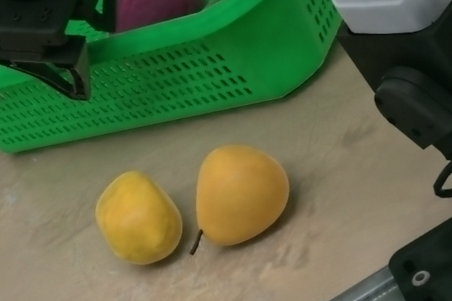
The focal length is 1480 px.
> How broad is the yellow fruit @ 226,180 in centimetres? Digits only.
5.2
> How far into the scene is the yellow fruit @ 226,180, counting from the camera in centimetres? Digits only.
86.0
